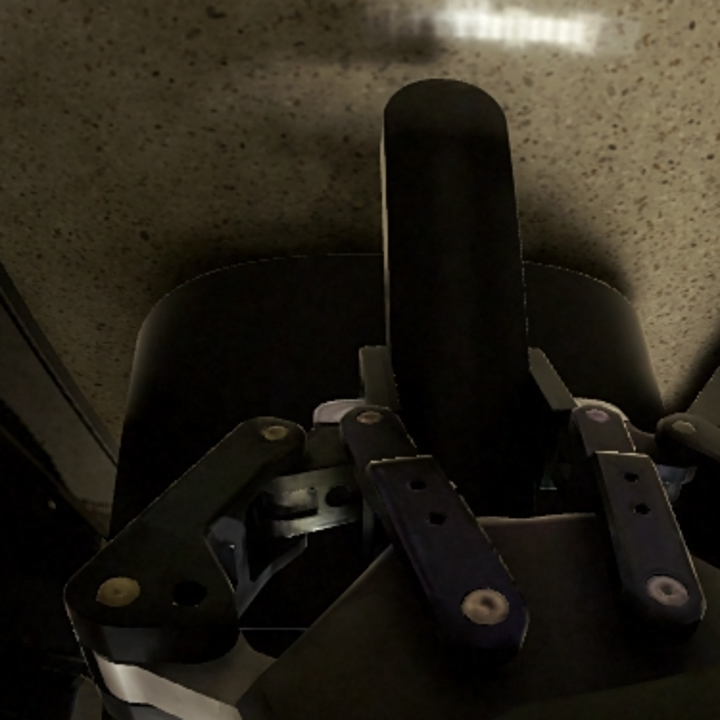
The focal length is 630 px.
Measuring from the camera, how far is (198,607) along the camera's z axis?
0.247 ft

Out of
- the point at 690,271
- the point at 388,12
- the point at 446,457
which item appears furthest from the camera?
the point at 690,271

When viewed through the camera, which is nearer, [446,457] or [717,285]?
[446,457]

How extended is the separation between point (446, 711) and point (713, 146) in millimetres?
240

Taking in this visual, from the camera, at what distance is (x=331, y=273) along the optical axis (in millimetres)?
238

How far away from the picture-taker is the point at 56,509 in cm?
36.1

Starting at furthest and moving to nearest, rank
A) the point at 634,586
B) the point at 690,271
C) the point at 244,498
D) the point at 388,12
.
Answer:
the point at 690,271 → the point at 388,12 → the point at 244,498 → the point at 634,586

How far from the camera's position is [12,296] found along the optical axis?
28.0 centimetres

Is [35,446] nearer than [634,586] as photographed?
No

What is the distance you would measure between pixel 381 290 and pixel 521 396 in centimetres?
9.5

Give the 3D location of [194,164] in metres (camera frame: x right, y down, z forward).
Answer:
(-0.063, -0.075, 0.229)

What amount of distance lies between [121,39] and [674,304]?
0.929 ft

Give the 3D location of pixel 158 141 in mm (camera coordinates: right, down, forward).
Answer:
(-75, -82, 219)

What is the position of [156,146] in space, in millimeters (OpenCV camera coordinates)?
(-77, -80, 221)

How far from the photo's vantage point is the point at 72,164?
22.4 cm

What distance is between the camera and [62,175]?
22.8 cm

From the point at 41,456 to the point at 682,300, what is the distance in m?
0.35

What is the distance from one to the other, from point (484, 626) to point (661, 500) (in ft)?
0.14

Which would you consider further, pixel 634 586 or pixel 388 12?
pixel 388 12

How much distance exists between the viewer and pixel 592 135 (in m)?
0.22

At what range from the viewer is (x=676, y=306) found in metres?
0.30

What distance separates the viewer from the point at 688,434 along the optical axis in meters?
0.12

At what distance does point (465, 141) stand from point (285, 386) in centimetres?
10.0
